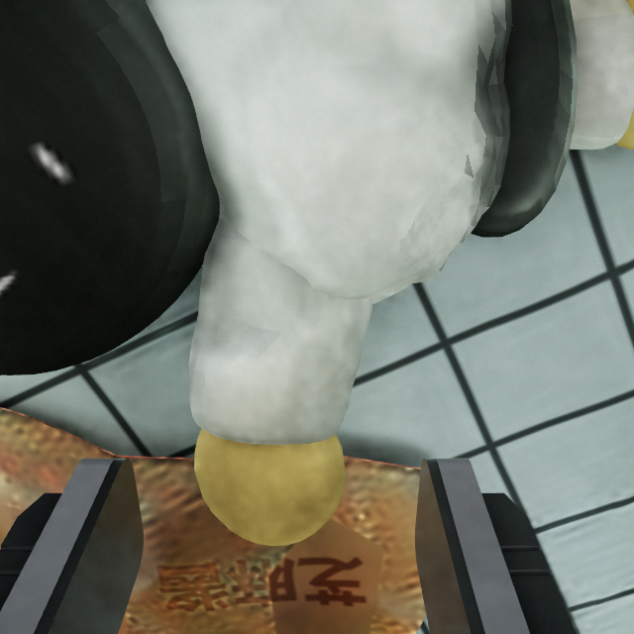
The depth at point (367, 403) is 7.1 inches.
The image puts point (192, 275) at a depth of 4.3 inches.
Between point (584, 620) and point (490, 146), the object deeper in the scene is point (584, 620).
The camera sees point (605, 91) at a depth of 4.5 inches.
The depth of point (587, 26) is 4.4 inches.
Taking depth into account, point (262, 268) and point (367, 403) are 3.5 inches apart.
The vector from point (605, 91) to point (192, 275) has a length of 3.1 inches.
The distance from the camera to point (262, 268) is 3.9 inches.
